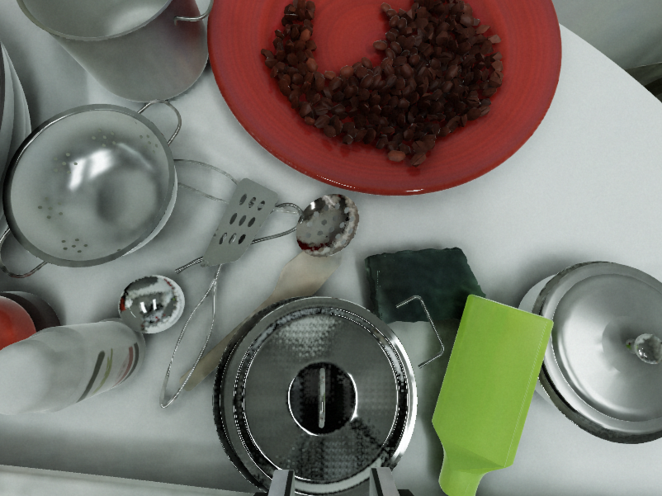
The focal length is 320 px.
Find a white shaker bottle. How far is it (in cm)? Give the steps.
Position in the image: (103, 352)
Opposite edges: (48, 327), (76, 403)
Size in the image = sqrt((76 - 48)^2 + (403 - 327)^2) = 81 px
Actual size ≈ 3.9 cm
Depth = focal length * actual size / size in the image = 320 * 3.9 / 81 = 15.4 cm
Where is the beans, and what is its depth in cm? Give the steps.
Position in the image: (371, 84)
Opposite edges: (340, 74), (394, 74)
Size in the image = 394 - 340 = 54 px
Actual size ≈ 4.1 cm
Depth = focal length * actual size / size in the image = 320 * 4.1 / 54 = 24.3 cm
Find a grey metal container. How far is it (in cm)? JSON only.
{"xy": [85, 0], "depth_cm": 22.6}
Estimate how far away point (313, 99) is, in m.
0.24
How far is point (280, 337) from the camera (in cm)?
17.0
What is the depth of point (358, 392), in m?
0.16
